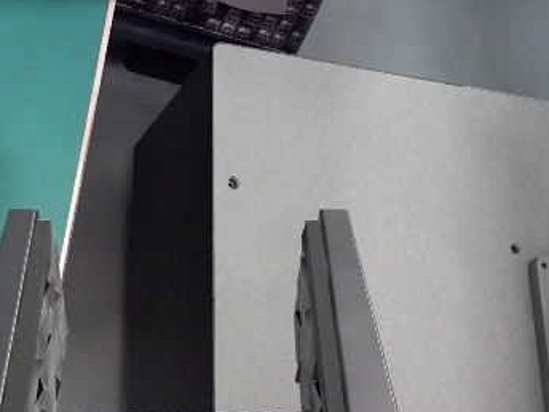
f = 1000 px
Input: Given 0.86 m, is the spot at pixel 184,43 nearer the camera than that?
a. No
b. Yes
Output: a
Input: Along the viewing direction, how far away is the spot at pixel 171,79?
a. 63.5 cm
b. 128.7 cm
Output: b
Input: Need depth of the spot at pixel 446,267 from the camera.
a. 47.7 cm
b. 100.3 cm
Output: b
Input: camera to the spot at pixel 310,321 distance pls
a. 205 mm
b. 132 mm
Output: b
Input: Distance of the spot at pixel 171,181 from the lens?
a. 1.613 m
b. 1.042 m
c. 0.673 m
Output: b
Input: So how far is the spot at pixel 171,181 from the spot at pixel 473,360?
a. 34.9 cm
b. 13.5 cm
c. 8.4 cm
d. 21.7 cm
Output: a
